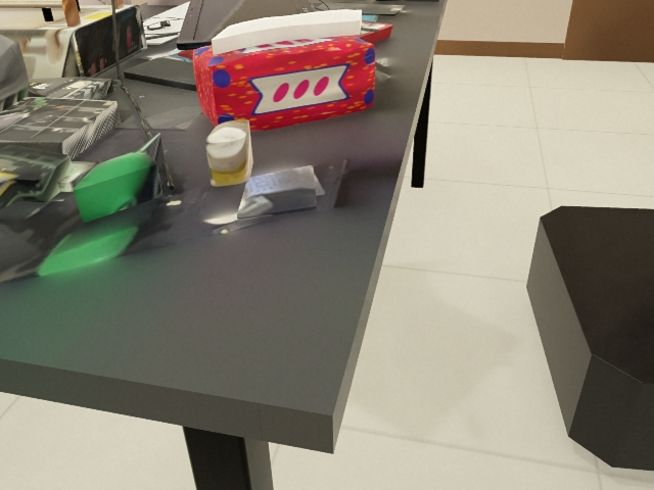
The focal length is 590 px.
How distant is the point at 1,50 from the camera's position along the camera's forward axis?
0.648 m

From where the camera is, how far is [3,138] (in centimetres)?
57.8

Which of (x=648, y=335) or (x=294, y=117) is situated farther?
(x=648, y=335)

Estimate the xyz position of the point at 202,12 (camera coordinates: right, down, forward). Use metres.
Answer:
(-0.223, -0.417, 1.048)

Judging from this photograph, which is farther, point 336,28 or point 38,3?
point 38,3

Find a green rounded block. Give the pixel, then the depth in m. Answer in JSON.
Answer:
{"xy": [114, 193], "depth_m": 0.480}

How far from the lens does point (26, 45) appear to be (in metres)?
0.766

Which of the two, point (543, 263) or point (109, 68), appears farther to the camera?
point (543, 263)

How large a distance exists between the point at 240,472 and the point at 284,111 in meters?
0.381

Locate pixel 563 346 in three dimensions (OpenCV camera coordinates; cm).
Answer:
(47.0, 20.2, 117.2)

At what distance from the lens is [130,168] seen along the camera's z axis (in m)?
0.485

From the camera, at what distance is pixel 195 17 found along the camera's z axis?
1.013m

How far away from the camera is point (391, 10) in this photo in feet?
3.864

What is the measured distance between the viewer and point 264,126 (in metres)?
0.633

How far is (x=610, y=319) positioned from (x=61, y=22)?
1026mm

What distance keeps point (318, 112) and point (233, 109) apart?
0.098 m

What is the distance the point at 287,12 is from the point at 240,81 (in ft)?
1.639

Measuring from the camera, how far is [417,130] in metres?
1.998

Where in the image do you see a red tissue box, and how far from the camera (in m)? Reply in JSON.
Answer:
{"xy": [289, 62], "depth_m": 0.613}

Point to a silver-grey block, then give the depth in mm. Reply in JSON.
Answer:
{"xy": [289, 191], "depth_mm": 504}

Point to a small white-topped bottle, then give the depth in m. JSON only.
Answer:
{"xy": [226, 140], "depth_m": 0.508}
